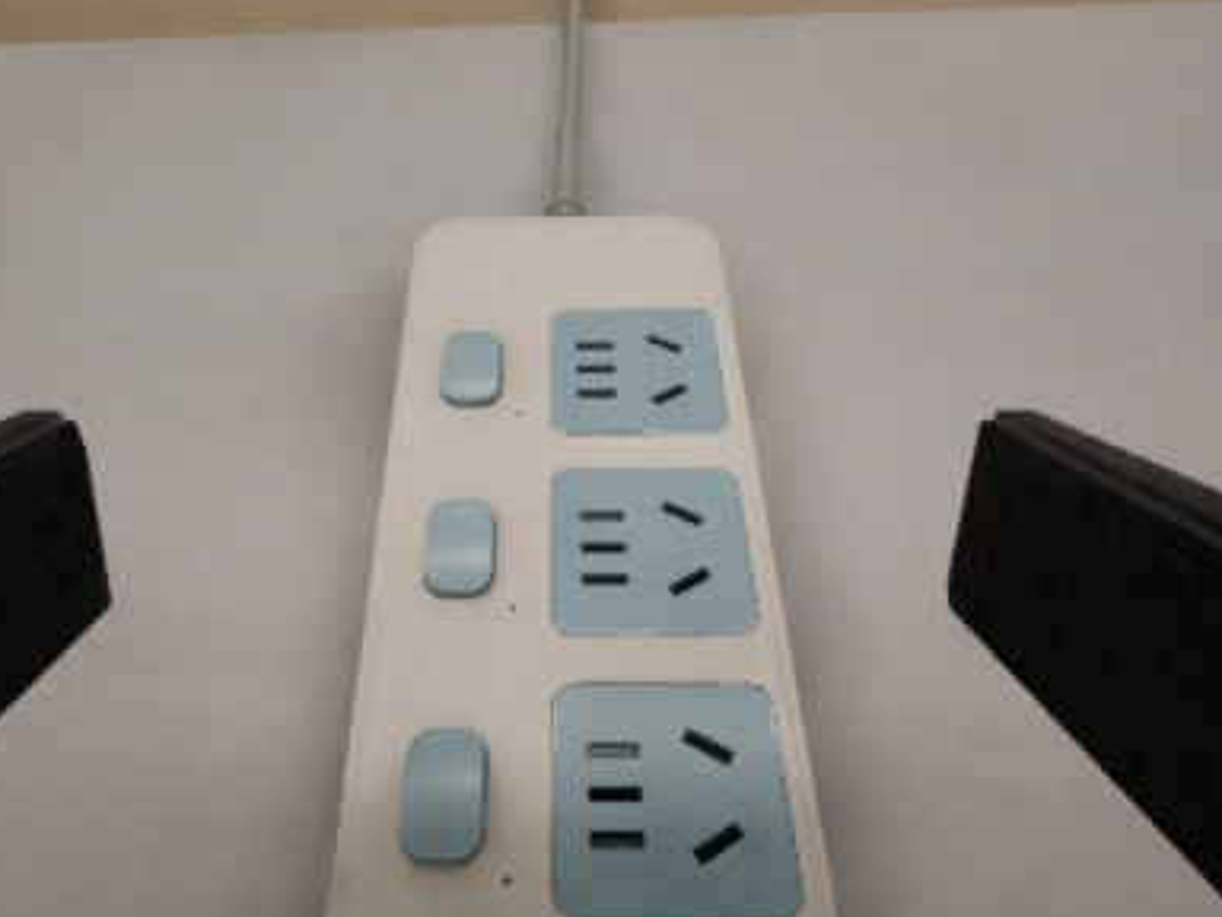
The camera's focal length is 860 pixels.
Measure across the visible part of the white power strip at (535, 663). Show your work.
Real size ≈ 6.9 cm
Edges: (357, 695), (785, 619)
Size in pixels = √((785 - 357)² + (695 - 619)²) = 435 px
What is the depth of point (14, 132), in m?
0.271
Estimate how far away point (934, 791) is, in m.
0.151
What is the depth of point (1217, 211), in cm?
23.9
